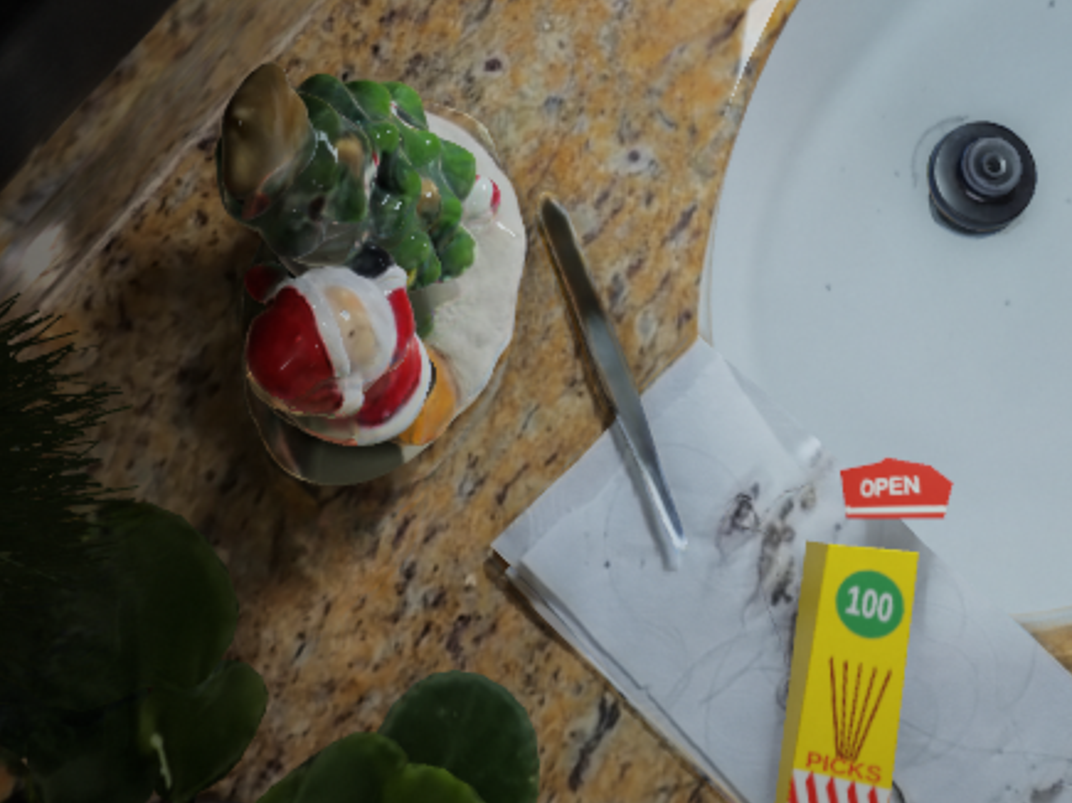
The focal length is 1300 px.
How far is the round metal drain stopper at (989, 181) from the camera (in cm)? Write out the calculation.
True span ≈ 4.9 cm
Opposite edges: (944, 136), (1021, 213)
Apparent span = √((1021 - 944)² + (213 - 136)²) = 109 px
Depth = focal length × true span / apparent span = 1300 × 4.9 / 109 = 58.4 cm
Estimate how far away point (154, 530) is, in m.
0.277
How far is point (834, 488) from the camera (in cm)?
40.2
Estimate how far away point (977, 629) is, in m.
0.397
